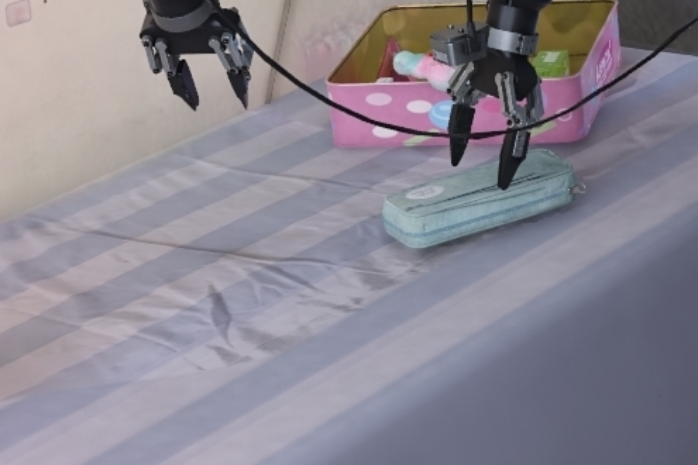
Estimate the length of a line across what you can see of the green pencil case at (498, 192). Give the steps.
Actual span ≈ 19.4 cm
Endpoints: (385, 227), (573, 170)
Span in pixels = √((573 - 385)² + (227 - 170)²) = 196 px
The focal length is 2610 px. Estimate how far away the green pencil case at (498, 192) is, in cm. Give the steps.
Depth = focal length · actual span / span in pixels = 2610 · 19.4 / 196 = 258.3 cm
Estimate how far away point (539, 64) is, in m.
2.874
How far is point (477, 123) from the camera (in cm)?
273.2
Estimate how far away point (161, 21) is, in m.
2.364
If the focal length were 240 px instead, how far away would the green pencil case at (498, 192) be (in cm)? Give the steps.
Depth = focal length · actual span / span in pixels = 240 · 19.4 / 196 = 23.8 cm
